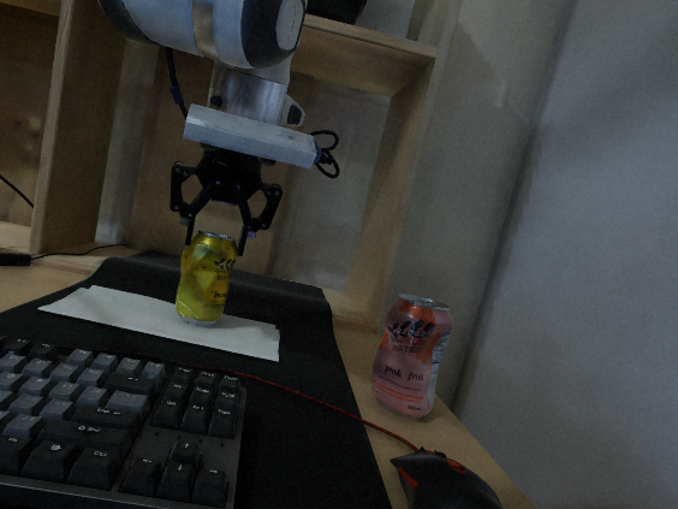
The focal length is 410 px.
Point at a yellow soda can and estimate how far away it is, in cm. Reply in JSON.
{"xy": [215, 270], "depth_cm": 52.7}
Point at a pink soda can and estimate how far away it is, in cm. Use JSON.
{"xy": [432, 323], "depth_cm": 40.7}
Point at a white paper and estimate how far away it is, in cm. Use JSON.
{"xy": [154, 320], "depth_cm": 52.4}
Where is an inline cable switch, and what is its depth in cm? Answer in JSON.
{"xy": [27, 259], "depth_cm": 65.6}
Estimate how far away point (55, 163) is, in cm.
67.5
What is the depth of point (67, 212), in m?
0.753
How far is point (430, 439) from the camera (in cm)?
39.0
